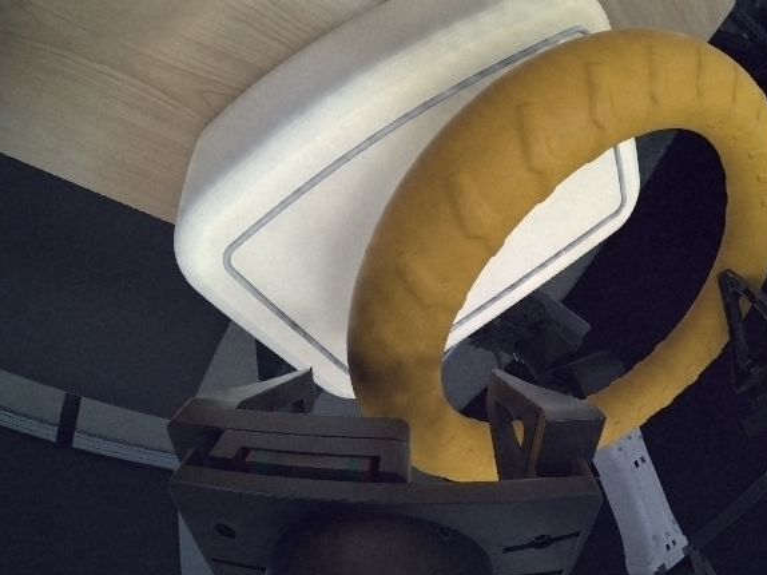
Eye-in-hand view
Operator question: is the surface at 549,258 to the gripper's left in this view?
no

right of the claw: the surface at 738,245?
yes

What 3D move, in the hand's own frame, puts the fingertips on the surface at 135,3 in centimetres?
Should be 17.2 cm to the left, 22.4 cm up and 6.3 cm forward.

Looking down the gripper's axis, how far ahead of the tips is the surface at 738,245 in centimetres?
About 3.9 cm.

Along the gripper's forward direction, how far do the fingertips have left to the surface at 549,258 in centimetres?
Estimated 6.4 cm.

Do the fingers need to come up or go down in the wrist cam's view to aim at the surface at 738,245?
Shift up.

